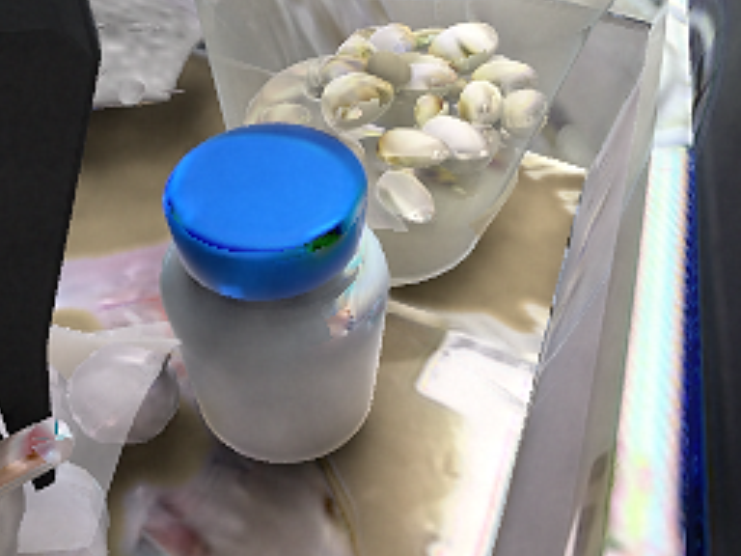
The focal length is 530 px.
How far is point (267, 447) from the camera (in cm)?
16.8
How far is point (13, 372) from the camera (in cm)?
7.3
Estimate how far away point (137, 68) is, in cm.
23.4
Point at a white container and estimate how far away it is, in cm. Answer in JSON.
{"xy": [238, 354], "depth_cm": 12.7}
